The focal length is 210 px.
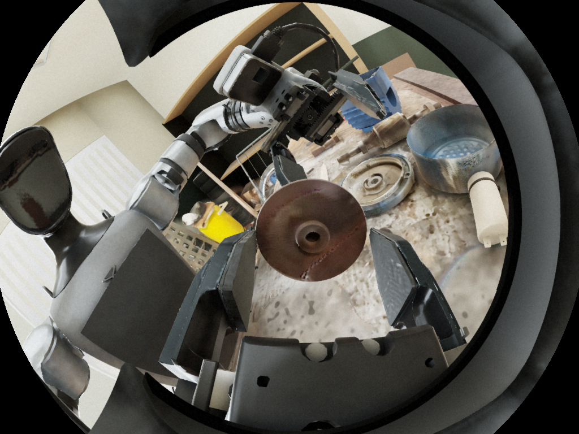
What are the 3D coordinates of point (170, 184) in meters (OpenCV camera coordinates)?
(-0.200, -0.055, 0.302)

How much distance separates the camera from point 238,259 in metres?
0.071

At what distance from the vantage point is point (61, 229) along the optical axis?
0.455 ft

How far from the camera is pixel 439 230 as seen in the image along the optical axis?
171mm

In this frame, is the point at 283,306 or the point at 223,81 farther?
the point at 283,306

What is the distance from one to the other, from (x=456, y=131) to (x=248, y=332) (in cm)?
41.2

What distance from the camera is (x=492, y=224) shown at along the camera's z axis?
10.6 centimetres

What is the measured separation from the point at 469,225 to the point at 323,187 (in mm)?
169

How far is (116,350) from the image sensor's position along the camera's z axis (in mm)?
132

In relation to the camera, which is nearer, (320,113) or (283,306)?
(320,113)

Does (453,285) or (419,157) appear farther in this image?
(419,157)

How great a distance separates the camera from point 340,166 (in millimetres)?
383

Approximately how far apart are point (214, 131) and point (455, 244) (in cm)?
39.0

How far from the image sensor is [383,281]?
0.272 feet

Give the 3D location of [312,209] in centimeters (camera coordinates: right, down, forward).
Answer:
(1.1, -0.4, 10.2)

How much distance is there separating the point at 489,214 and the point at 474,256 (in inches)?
1.63

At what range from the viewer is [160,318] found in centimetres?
19.1
